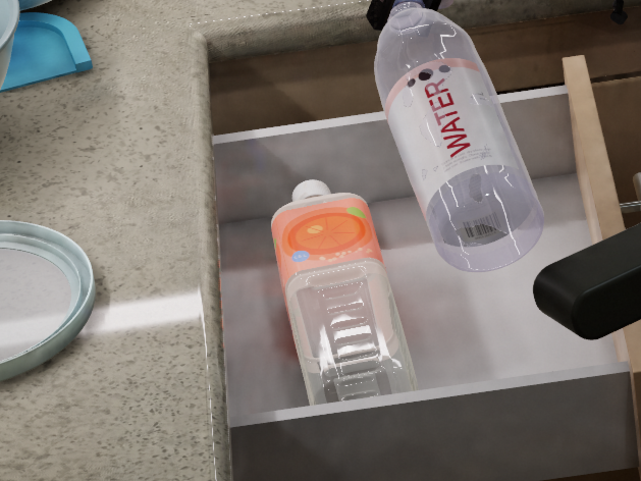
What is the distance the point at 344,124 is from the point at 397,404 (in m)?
0.363

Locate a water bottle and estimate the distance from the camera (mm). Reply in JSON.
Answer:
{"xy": [443, 72], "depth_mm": 2422}

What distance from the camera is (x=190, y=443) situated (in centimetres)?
227.2

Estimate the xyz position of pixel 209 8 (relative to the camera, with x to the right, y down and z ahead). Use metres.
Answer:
(-0.091, -0.189, 2.732)

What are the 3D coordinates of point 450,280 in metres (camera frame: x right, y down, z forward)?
(0.101, 0.031, 2.598)

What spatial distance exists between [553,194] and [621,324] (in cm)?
104.0

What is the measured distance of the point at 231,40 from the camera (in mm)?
2712

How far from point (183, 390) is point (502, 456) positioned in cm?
24.0

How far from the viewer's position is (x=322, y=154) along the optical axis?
2.668m

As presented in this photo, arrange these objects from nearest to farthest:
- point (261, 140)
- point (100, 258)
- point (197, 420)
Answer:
point (197, 420) < point (100, 258) < point (261, 140)

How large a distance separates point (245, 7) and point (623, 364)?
53.5 cm

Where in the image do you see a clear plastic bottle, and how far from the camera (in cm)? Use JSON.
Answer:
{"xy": [352, 286], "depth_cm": 246.9}

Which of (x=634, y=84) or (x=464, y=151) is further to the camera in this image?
(x=634, y=84)

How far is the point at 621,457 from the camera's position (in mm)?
2397

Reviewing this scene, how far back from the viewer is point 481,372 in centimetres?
249.9

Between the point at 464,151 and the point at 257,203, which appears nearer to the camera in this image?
the point at 464,151

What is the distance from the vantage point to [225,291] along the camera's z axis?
262.5 cm

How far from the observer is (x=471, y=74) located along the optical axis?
242.7 cm

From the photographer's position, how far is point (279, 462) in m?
2.381
